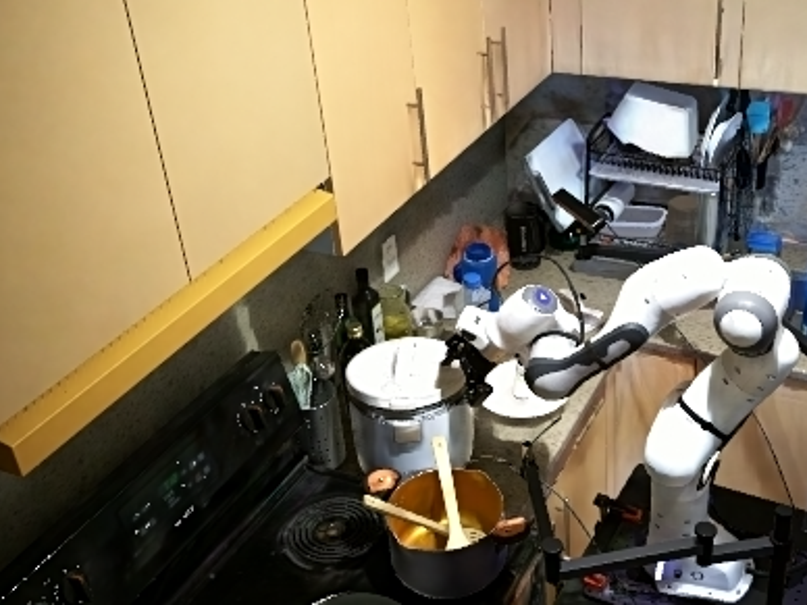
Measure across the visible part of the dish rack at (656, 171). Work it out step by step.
Physical size ≈ 47.8 cm
Edge pixels: (584, 176), (752, 192)
Size in the image = √((752 - 584)² + (192 - 176)²) = 169 px
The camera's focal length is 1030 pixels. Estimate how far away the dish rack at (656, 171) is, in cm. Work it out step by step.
Distance = focal length · physical size / size in the image = 1030 · 47.8 / 169 = 291.3 cm
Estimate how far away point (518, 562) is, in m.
1.997
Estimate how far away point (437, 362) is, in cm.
222.5
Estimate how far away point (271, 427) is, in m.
2.139
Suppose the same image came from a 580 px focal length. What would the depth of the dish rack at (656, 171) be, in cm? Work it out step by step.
Distance = focal length · physical size / size in the image = 580 · 47.8 / 169 = 164.0 cm
